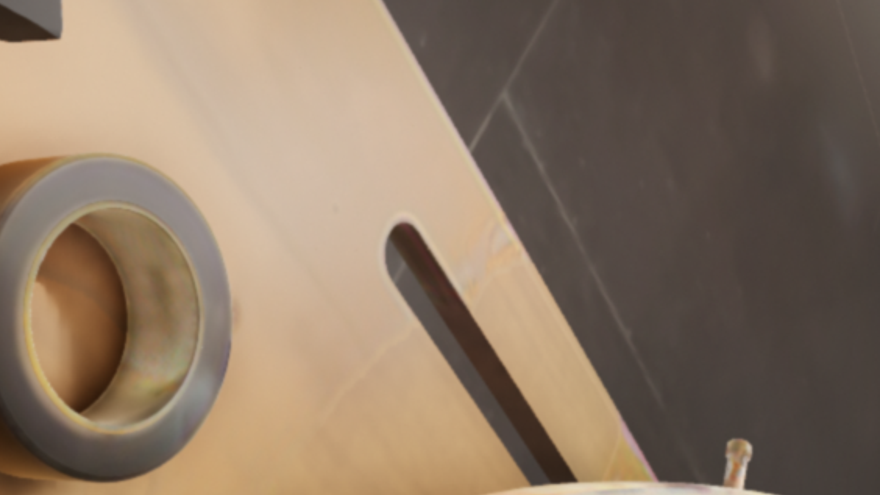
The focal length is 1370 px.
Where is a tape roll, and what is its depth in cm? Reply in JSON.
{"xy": [2, 381], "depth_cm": 21.4}
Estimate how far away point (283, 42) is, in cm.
30.0
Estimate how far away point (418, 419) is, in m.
0.340
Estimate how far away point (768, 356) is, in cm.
191.2
